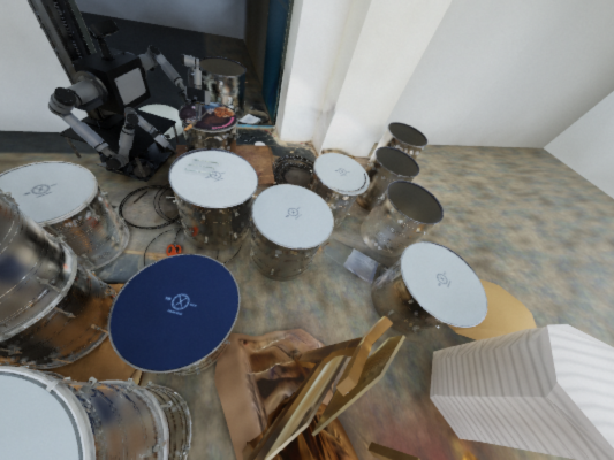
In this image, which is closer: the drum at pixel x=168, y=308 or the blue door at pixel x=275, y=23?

The drum.

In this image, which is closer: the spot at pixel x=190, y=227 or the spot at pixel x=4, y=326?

The spot at pixel x=4, y=326.

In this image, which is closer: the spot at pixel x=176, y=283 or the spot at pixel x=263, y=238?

The spot at pixel x=176, y=283.

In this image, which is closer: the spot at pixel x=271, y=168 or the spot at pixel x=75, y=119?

The spot at pixel x=75, y=119.

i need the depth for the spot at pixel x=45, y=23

106.3 cm.

